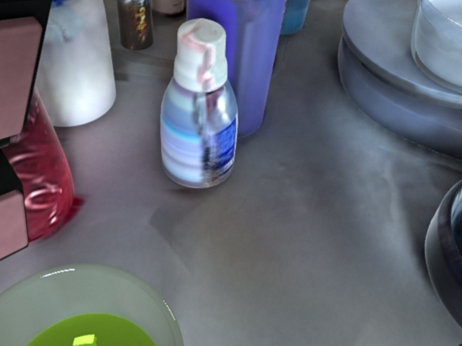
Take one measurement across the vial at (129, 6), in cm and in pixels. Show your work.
Actual size ≈ 2.3 cm
Opposite edges: (116, 8), (151, 5)
Size in the image = √((151 − 116)² + (8 − 5)²) = 35 px
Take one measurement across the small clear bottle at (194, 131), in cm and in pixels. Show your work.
Actual size ≈ 3.8 cm
Opposite edges: (160, 130), (236, 134)
Size in the image = √((236 − 160)² + (134 − 130)²) = 76 px
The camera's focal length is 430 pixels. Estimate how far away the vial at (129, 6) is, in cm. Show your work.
Depth = focal length × actual size / size in the image = 430 × 2.3 / 35 = 28.3 cm
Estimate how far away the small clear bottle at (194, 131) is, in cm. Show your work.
Depth = focal length × actual size / size in the image = 430 × 3.8 / 76 = 21.5 cm
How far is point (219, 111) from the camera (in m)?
0.20
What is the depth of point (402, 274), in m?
0.21
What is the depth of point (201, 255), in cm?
20.6
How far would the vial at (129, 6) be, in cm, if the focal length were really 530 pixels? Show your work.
Depth = focal length × actual size / size in the image = 530 × 2.3 / 35 = 34.8 cm
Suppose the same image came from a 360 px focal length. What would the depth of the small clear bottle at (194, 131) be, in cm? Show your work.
Depth = focal length × actual size / size in the image = 360 × 3.8 / 76 = 18.0 cm
